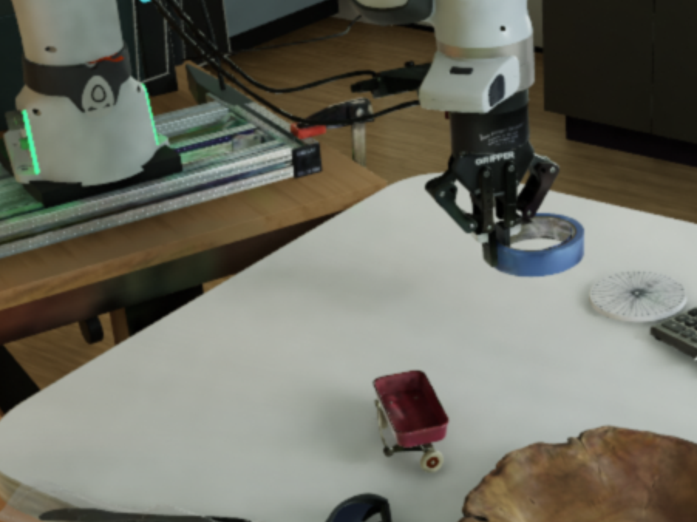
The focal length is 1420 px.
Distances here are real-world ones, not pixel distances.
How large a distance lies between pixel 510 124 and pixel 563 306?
0.261 metres

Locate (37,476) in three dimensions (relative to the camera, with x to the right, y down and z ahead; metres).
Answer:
(-0.275, 0.193, 1.299)

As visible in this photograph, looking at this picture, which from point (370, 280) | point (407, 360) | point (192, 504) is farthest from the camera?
point (370, 280)

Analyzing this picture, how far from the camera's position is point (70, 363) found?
2960 mm

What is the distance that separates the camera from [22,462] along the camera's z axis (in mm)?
1322

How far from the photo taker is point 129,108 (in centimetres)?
171.3

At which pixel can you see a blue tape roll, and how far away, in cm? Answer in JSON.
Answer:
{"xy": [574, 241], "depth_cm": 136.9}

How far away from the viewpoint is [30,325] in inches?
64.45

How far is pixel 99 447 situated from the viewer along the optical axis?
52.42 inches

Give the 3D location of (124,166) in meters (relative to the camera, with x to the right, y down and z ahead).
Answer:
(-0.259, -0.110, 1.713)

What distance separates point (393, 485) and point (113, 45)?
0.695m

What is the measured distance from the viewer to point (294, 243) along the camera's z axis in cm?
167.9

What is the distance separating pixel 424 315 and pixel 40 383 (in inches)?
61.91

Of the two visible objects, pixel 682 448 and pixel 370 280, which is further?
pixel 370 280

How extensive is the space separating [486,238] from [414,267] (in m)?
0.231

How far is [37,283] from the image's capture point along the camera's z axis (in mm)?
1619

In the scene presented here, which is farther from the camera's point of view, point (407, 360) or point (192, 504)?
point (407, 360)

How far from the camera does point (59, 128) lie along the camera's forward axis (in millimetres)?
1687
